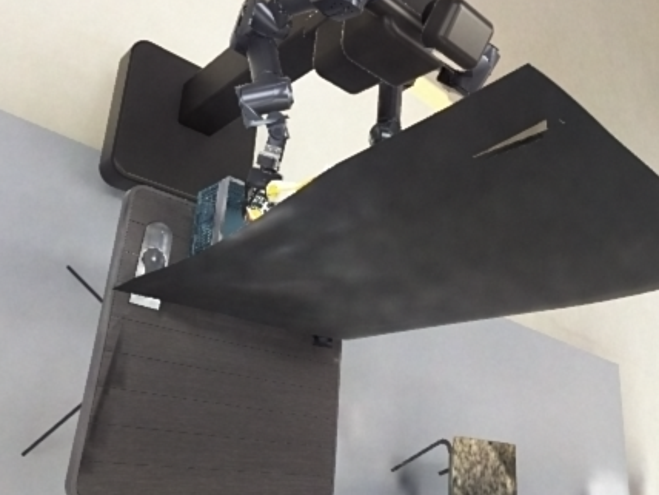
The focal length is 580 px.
Query: Determine the distance from pixel (499,299) to pixel (145,196).
a. 0.47 m b. 0.90 m
Result: b
Query: Tell me: pixel (145,65) or pixel (105,449), which is nearer the camera?
a. pixel (145,65) b. pixel (105,449)
Result: b
Query: From the camera's point of view, is pixel (296,272) more than 2.6 m away?
a. Yes b. No
Result: b
Query: Pixel (296,272) is how far from pixel (194,88)?
a. 0.63 m b. 1.28 m c. 2.60 m
Result: b
Query: I'd like the distance from the camera to pixel (542,298).
a. 1.26 m b. 0.61 m c. 2.62 m
Result: a
Query: Could you tell me how far apart pixel (145,65) and pixel (542,298) really are?
a. 1.08 m b. 1.64 m
Result: b
Query: Depth ordering question: pixel (194,88) in front of pixel (145,196) relative to the camera?
a. No b. Yes
Result: a
